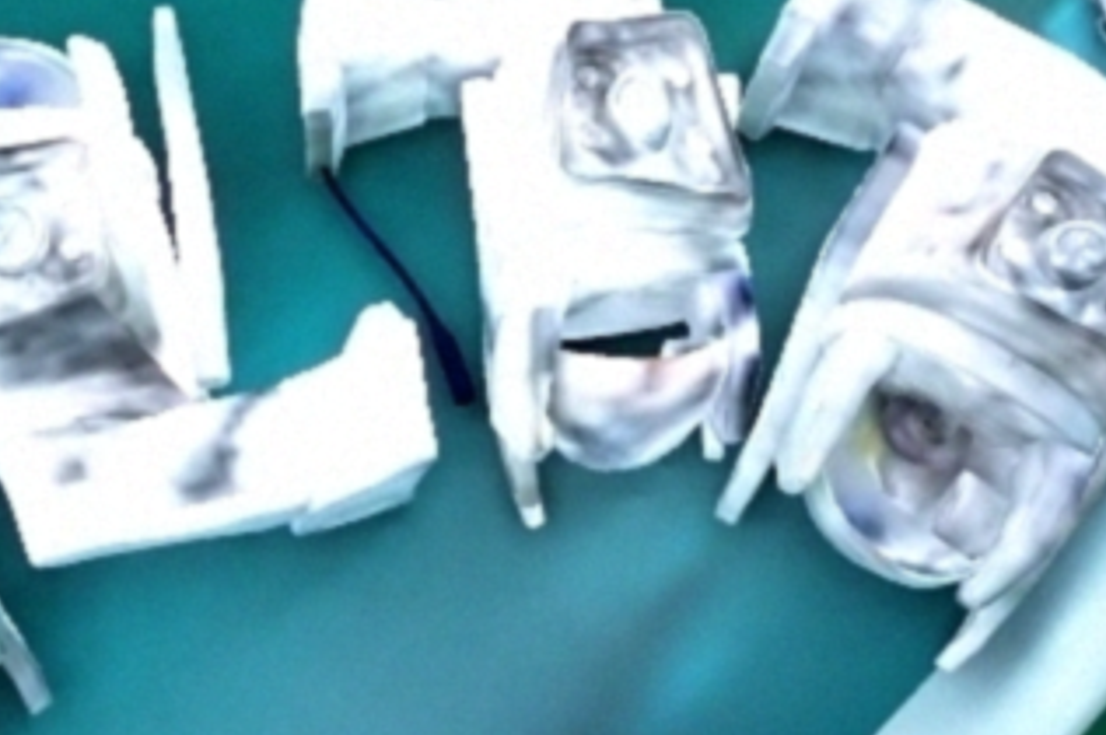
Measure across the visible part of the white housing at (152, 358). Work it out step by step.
Actual span ~ 16.8 cm
Edge pixels: (96, 42), (185, 542)
Span in pixels = sqrt((185 - 96)**2 + (542 - 42)**2) = 508 px
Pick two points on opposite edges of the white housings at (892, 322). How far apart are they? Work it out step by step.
Actual span ~ 18.4 cm
Edge pixels: (781, 489), (1070, 56)
Span in pixels = sqrt((1070 - 781)**2 + (489 - 56)**2) = 521 px
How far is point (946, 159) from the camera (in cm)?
49.7
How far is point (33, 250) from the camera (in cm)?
43.1
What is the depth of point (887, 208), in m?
0.517
